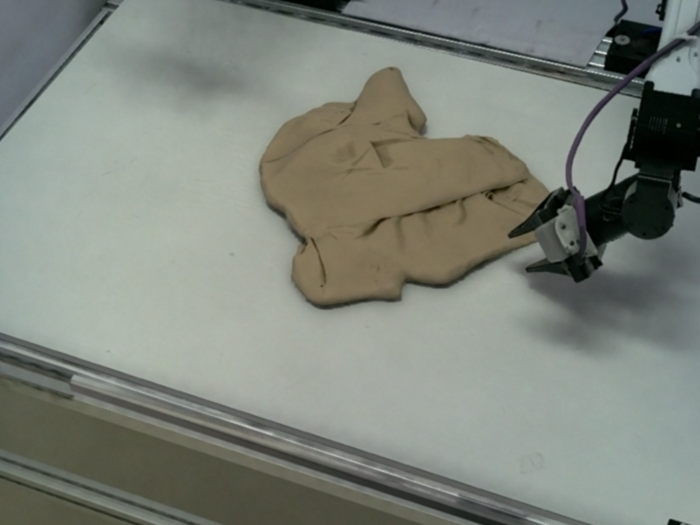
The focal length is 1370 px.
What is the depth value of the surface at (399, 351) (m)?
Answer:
1.61 metres
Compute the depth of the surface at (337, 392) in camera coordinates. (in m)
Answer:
1.57 metres
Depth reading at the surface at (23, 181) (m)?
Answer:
1.84 metres
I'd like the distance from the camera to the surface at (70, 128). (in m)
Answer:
1.91 metres
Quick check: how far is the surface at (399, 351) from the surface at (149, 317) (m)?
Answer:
0.31 metres
